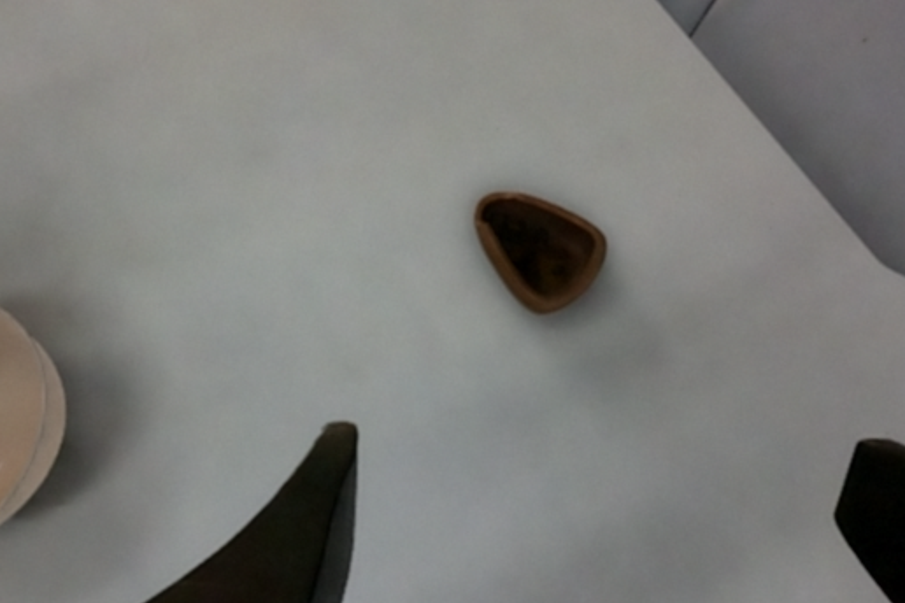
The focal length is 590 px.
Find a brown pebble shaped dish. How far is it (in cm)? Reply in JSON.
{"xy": [518, 283], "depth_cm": 39.0}
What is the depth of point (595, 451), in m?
0.384
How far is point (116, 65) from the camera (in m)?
0.470
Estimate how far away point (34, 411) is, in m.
0.377
